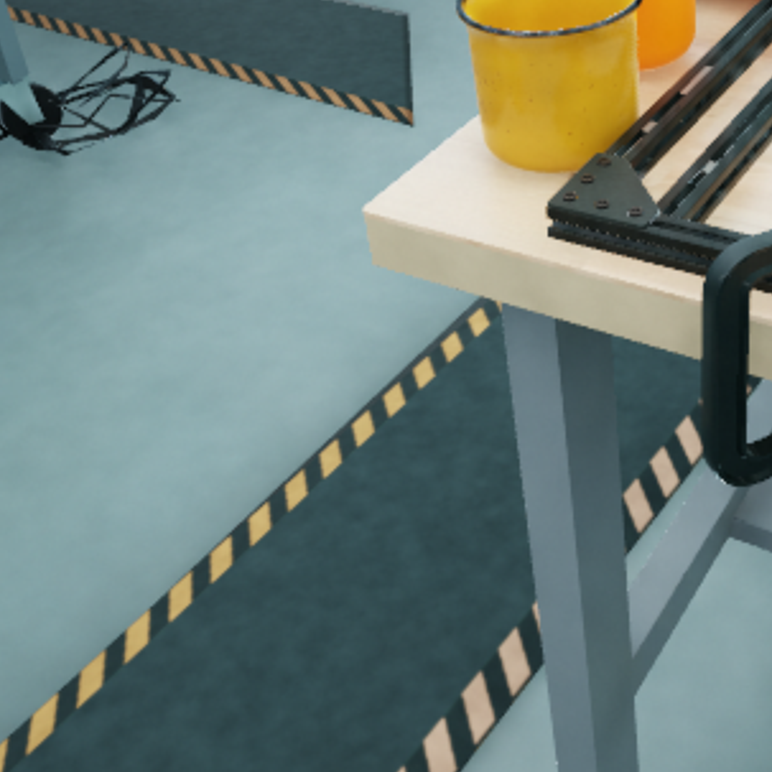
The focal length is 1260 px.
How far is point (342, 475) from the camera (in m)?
1.737
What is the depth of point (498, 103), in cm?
74.0
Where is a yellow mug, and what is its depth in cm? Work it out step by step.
Pixel: (528, 44)
Opposite edges: (471, 66), (636, 66)
Apparent size = 636 − 471 = 165 px
Real size ≈ 9.7 cm
Distance = focal length × real size / apparent size = 1260 × 9.7 / 165 = 74.1 cm
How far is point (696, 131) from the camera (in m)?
0.785
